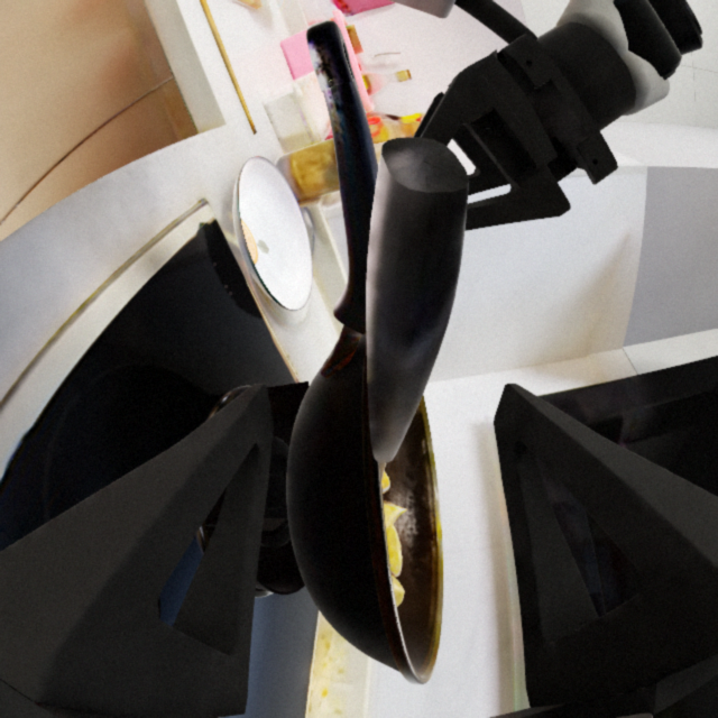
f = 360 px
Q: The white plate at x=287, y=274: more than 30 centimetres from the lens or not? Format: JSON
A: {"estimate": true}
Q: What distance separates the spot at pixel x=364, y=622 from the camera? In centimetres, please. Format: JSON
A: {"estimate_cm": 16.2}
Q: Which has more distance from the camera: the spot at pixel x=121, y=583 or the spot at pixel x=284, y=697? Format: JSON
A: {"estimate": "spot at pixel x=284, y=697"}
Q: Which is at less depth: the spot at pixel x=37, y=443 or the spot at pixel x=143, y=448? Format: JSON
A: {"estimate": "spot at pixel x=37, y=443"}
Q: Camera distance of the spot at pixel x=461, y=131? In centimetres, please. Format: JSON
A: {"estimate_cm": 17.3}
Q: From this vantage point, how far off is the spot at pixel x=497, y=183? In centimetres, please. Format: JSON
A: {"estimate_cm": 18.8}
